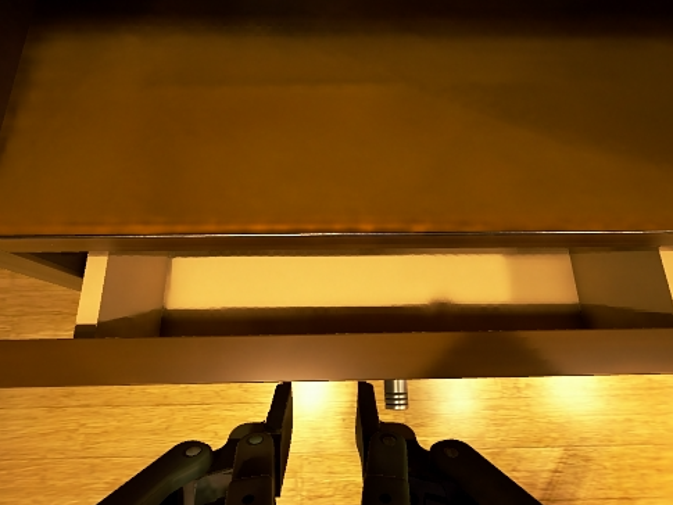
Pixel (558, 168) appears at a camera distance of 147 mm.
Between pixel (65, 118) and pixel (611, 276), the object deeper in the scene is pixel (611, 276).
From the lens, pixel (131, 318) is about 211 mm away.
